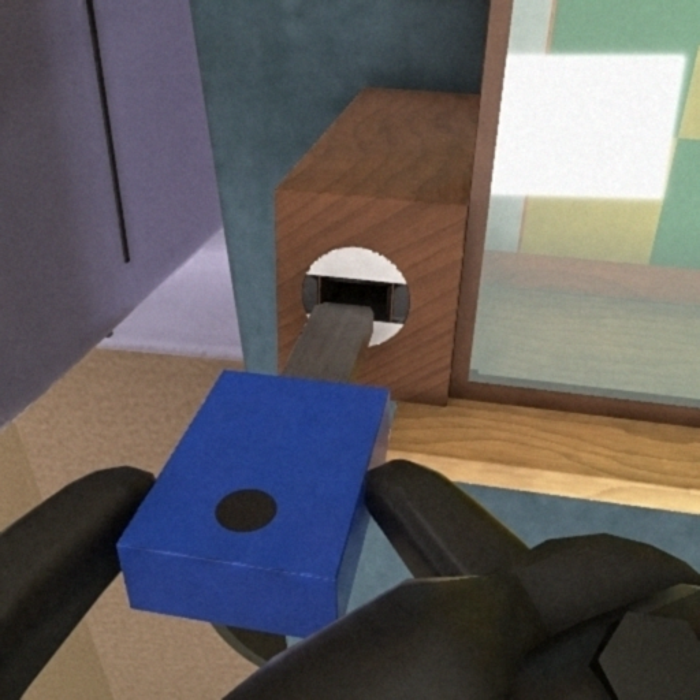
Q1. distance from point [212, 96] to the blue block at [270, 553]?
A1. 199 mm

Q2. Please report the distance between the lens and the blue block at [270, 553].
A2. 95 mm

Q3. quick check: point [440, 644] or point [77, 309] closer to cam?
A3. point [440, 644]

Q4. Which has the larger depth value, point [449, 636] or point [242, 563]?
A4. point [242, 563]

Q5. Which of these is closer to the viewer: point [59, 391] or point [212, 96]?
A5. point [212, 96]

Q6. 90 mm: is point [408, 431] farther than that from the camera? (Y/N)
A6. Y

